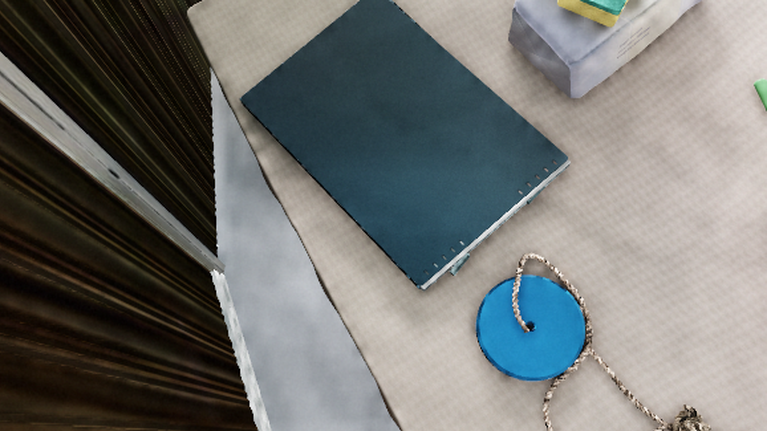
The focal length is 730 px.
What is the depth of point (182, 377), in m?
0.967
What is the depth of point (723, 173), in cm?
75.3
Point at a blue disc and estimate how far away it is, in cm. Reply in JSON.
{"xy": [494, 330], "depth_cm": 71.8}
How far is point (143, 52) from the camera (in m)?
1.143
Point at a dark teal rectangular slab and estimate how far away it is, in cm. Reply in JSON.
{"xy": [441, 146], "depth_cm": 77.7}
